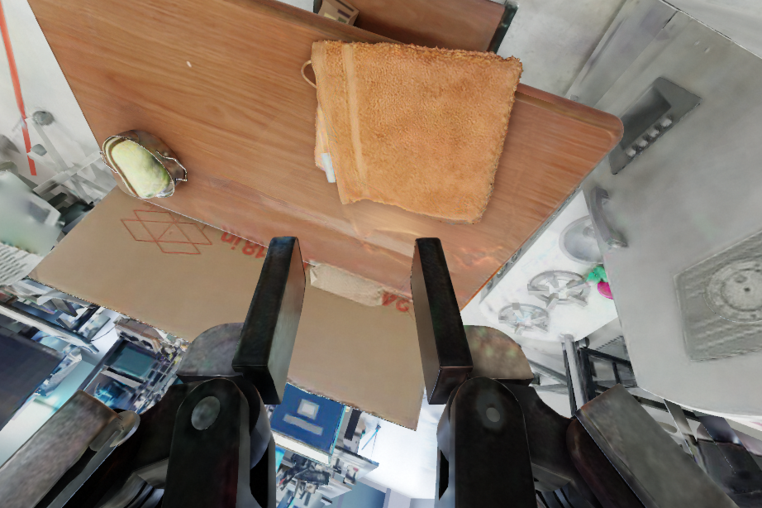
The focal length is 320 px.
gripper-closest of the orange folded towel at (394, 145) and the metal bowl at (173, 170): the orange folded towel
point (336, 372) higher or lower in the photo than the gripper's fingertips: lower
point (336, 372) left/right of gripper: left
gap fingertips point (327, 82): 238 mm
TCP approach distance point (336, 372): 114 mm
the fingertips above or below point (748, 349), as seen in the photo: above
